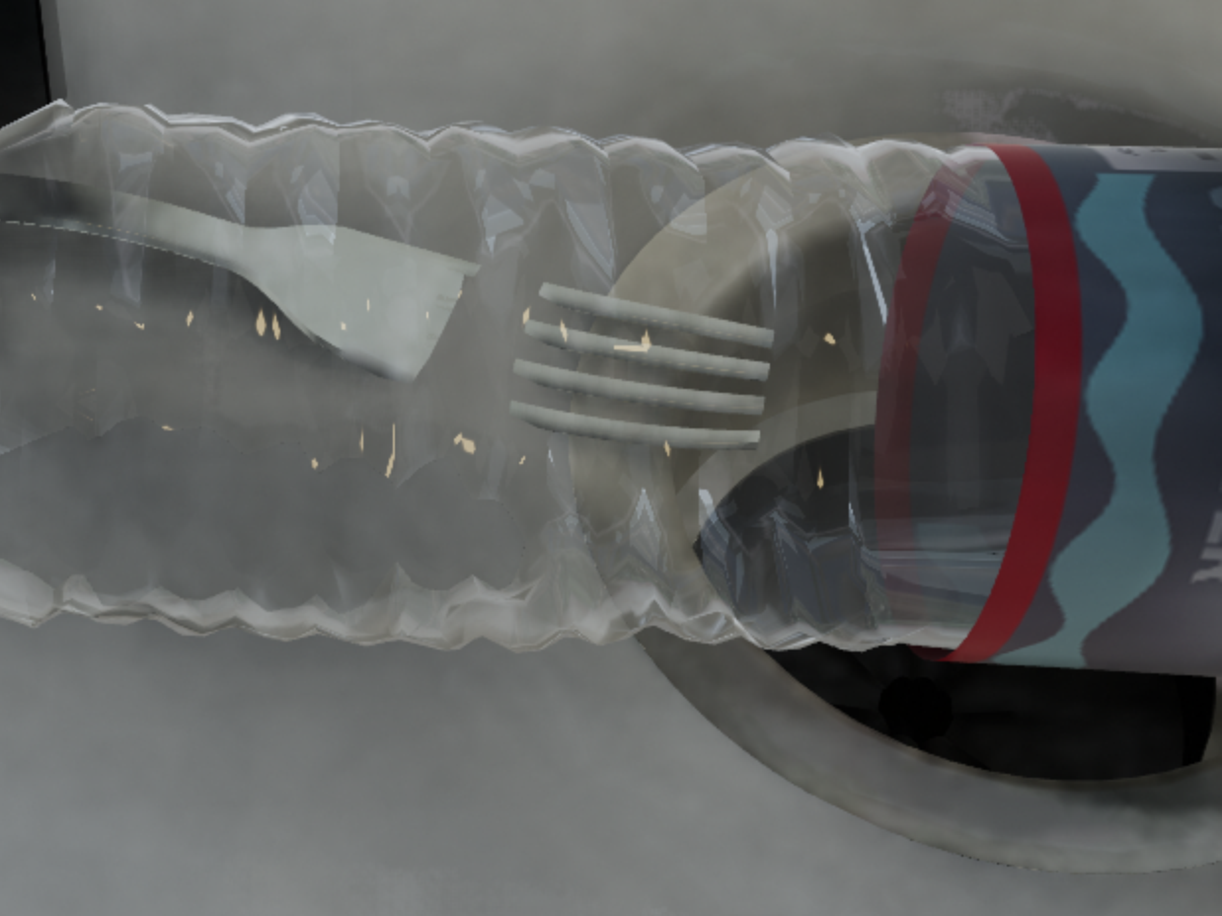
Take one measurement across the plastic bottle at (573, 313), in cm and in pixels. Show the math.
Real size ≈ 5.2 cm
Endpoints: (560, 639), (581, 134)
Size in pixels = sqrt((581 - 560)^2 + (639 - 134)^2) = 505 px
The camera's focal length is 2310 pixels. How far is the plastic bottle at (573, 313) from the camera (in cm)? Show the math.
Depth = focal length * real size / size in pixels = 2310 * 5.2 / 505 = 23.8 cm
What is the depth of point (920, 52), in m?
0.328
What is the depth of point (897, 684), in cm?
35.8
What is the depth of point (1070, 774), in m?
0.334
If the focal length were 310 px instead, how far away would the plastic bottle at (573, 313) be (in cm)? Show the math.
Depth = focal length * real size / size in pixels = 310 * 5.2 / 505 = 3.2 cm
